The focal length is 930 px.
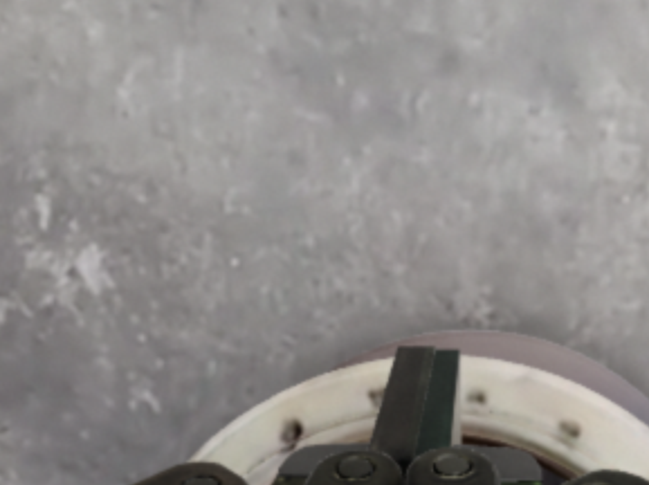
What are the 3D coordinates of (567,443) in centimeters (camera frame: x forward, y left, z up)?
(22.1, -5.9, -5.0)

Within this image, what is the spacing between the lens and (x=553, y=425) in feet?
0.732

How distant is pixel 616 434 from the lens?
0.221 meters

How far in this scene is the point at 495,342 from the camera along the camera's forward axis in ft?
0.914

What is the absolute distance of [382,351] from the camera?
0.286m

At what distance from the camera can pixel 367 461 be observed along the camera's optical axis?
12.0 cm

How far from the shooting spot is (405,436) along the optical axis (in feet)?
0.427

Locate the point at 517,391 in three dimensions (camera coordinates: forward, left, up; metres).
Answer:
(0.226, -0.048, -0.038)

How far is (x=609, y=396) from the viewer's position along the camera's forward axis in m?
0.270

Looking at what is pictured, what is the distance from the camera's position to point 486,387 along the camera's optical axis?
227 millimetres

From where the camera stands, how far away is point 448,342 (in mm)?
282

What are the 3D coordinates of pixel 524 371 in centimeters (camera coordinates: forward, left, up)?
(22.7, -5.0, -3.3)

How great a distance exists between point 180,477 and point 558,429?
0.420 feet
